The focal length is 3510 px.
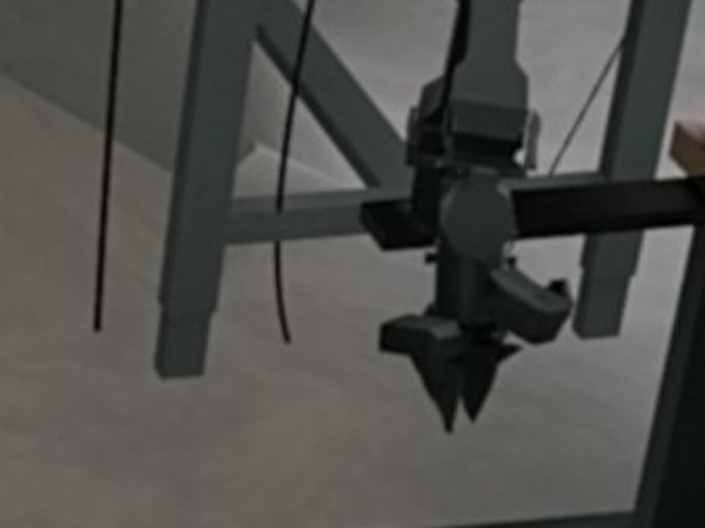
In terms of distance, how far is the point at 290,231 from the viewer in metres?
4.54

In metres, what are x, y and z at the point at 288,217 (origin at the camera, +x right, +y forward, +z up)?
(-0.083, 4.522, 0.060)

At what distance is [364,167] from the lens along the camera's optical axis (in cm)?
467.1

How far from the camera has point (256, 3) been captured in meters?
4.33

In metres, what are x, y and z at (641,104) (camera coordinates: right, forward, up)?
(0.380, 4.642, 0.210)

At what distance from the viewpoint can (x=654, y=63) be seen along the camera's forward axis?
4614 millimetres

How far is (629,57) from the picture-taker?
15.124 ft

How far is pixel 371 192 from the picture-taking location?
4583mm

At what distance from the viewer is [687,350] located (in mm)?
3558

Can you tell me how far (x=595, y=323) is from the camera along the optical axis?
4.82 metres

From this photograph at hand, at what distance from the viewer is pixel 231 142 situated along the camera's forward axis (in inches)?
174.27

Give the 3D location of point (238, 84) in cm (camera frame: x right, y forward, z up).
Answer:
(-14.3, 438.4, 22.5)

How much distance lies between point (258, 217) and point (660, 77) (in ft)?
1.87
